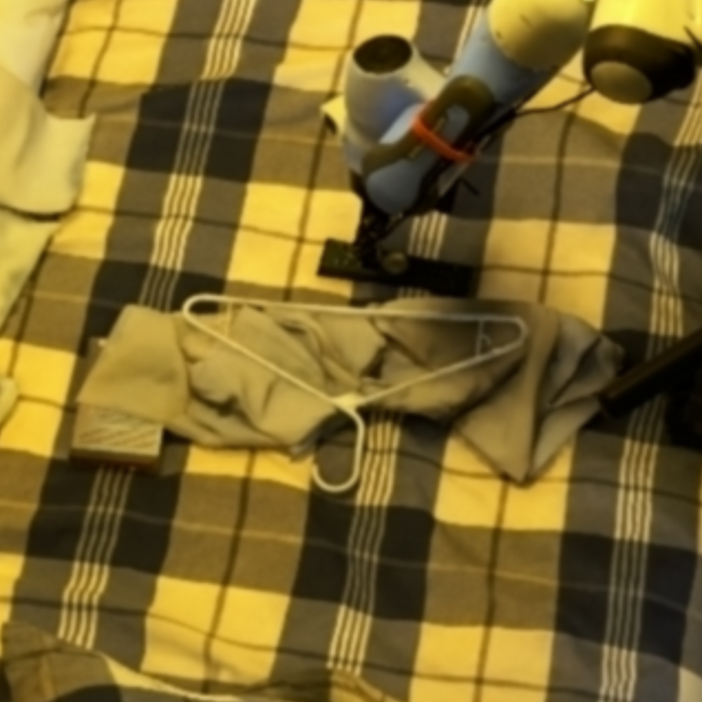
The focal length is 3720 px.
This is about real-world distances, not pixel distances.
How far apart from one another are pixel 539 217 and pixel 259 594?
65.5 centimetres

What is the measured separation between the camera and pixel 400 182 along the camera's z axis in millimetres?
4244

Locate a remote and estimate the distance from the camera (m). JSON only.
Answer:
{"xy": [334, 259], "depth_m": 4.602}

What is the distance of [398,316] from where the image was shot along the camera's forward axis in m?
4.497

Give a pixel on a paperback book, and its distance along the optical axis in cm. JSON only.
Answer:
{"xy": [91, 431], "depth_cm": 443.6}

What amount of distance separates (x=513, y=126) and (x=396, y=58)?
0.426 m

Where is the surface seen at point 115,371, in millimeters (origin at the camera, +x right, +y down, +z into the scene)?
(-284, 25, 4481)

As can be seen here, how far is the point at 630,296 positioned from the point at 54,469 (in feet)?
2.429

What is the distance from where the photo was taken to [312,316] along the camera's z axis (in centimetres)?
451.1

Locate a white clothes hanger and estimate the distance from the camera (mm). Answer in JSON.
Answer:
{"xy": [347, 400], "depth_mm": 4455}

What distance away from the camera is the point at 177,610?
4.308 m

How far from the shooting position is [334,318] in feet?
14.772

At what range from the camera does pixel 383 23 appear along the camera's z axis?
4788 millimetres

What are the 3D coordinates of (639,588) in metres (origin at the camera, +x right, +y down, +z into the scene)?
(0.333, 0.275, 4.326)

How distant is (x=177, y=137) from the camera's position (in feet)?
15.520

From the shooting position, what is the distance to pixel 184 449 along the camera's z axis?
4.455 m

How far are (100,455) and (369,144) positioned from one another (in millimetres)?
491

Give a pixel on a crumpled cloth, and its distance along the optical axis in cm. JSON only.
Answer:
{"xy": [557, 369], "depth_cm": 447.2}
